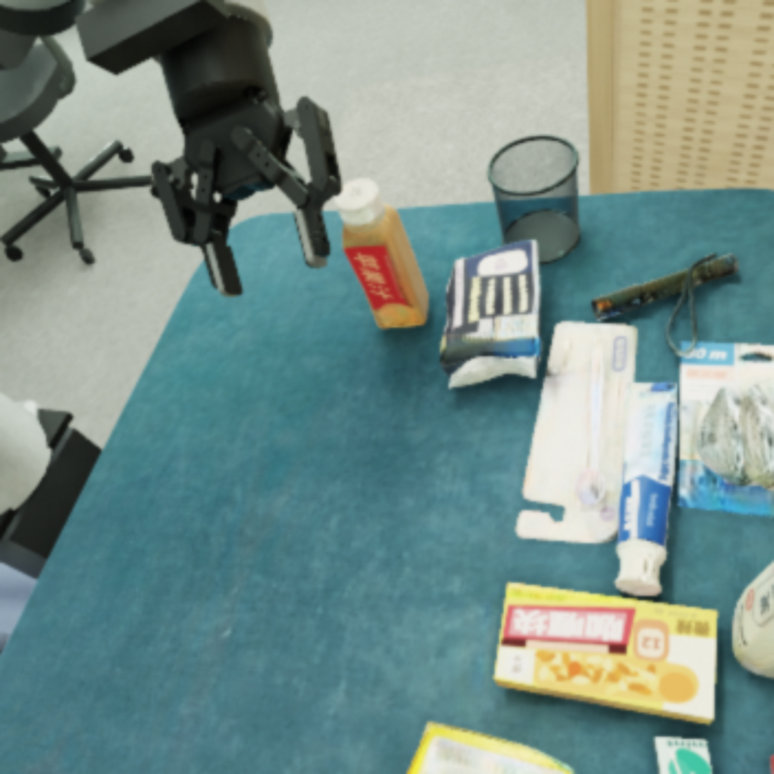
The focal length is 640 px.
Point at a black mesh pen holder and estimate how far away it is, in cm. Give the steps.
Position in the image: (548, 198)
Endpoints: (526, 136), (553, 261)
Apparent size = √((553 − 526)² + (261 − 136)²) = 128 px
True size ≈ 12.6 cm
Distance = focal length × true size ÷ apparent size = 640 × 12.6 ÷ 128 = 63.0 cm
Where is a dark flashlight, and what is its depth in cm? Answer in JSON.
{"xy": [684, 278], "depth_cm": 61.6}
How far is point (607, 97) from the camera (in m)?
0.81
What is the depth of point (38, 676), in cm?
57.6
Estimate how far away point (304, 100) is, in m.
0.43
